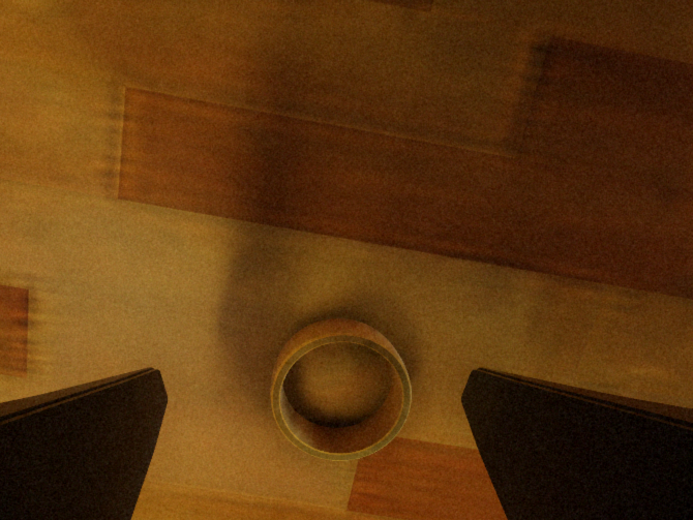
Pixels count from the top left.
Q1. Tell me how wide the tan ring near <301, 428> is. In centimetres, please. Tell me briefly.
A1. Best guess: 3.9 centimeters.

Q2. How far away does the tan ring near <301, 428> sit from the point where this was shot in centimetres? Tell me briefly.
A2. The depth is 13.2 centimeters.

